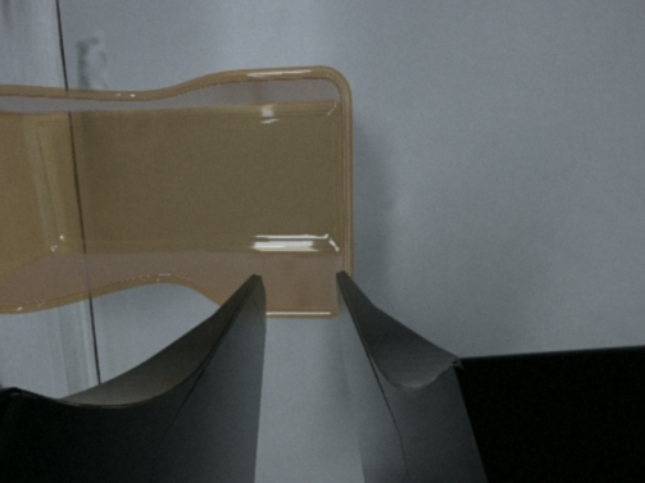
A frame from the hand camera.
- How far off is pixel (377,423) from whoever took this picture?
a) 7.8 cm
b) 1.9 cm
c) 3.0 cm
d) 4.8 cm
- a) 7.8 cm
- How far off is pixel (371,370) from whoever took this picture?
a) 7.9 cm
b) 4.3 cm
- a) 7.9 cm
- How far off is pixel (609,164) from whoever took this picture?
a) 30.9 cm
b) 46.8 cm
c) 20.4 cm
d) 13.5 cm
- c) 20.4 cm
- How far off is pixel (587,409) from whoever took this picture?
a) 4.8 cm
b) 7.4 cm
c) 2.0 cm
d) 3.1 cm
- d) 3.1 cm
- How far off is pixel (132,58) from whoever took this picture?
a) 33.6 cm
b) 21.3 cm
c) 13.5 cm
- b) 21.3 cm
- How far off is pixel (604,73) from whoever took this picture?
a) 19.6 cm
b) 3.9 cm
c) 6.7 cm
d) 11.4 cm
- a) 19.6 cm
